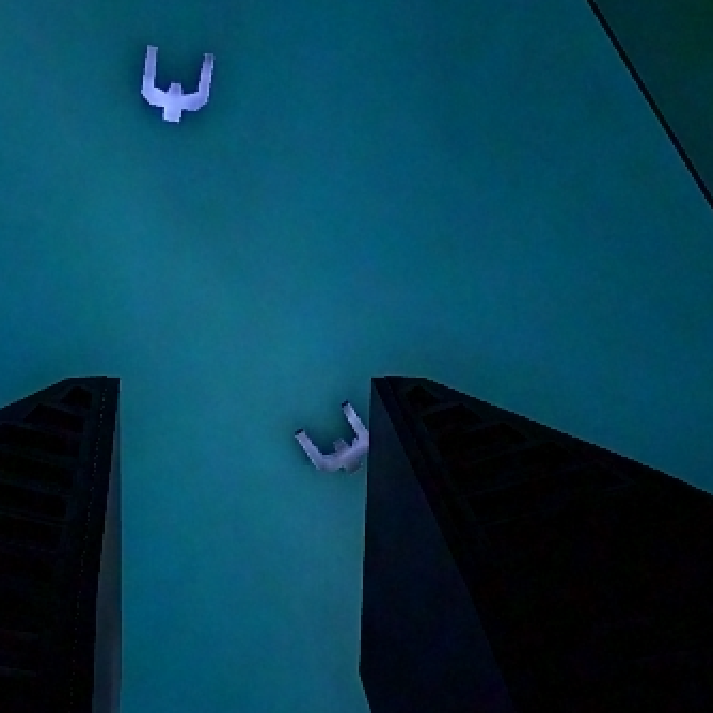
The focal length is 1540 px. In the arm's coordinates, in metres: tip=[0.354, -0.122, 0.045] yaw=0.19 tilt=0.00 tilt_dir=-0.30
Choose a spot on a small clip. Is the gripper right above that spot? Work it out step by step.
Small clip: at (349, 453)
Spot straight below the gripper: (223, 400)
Error right in the image ≈ 0.013 m
Error up in the image ≈ -0.005 m
Image right, in the arm's axes = (cos(yaw), sin(yaw)) = (cos(0.19), sin(0.19)) = (0.982, 0.189)
Image up, in the arm's axes = (-sin(yaw), cos(yaw)) = (-0.189, 0.982)
Move = error right × image right + error up × image up = 0.013 × (0.982, 0.189) + (-0.005) × (-0.189, 0.982) = (0.014, -0.002) m
Goal = tip + move = (0.354, -0.122) + (0.014, -0.002) = (0.368, -0.124) m
Length of the move = √(0.014² + (-0.002)²) = 0.014 m
Lined up (within 0.02 m)? 0.014 < 0.02, so yes
